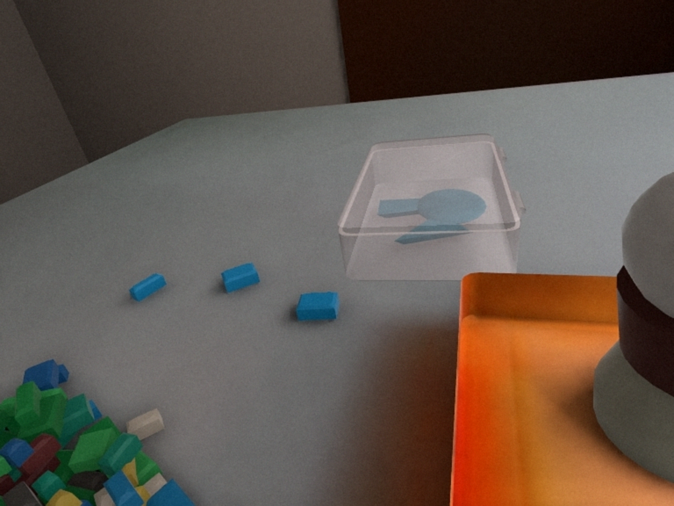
Input: How distant is the blue block at (20,450) from the surface at (324,304) (centimeters)?
Output: 8.9 cm.
Input: What's the front-to-back distance from the surface at (53,444) to the clear tray at (455,216), relative to the camera (centimeters)?
Output: 3.6 cm.
Input: Let me know the depth of the teal block at (120,450). [centimeters]
Output: 9.6 cm.
Input: Give the 3D distance separating the teal block at (120,450) and the clear tray at (455,216). [centimeters]
Output: 11.5 cm.
Input: Is the surface at (324,304) less than 30 cm from the camera?
Output: Yes.
Input: How far from the camera would you say the blue block at (20,450) is (centimeters)?
Output: 9.7 cm.
Input: How far from the camera would you say the surface at (514,405) is (centimeters)?
Output: 10.4 cm.
Input: The surface at (548,379) is how far from the camera (centimeters)?
Output: 10.9 cm.
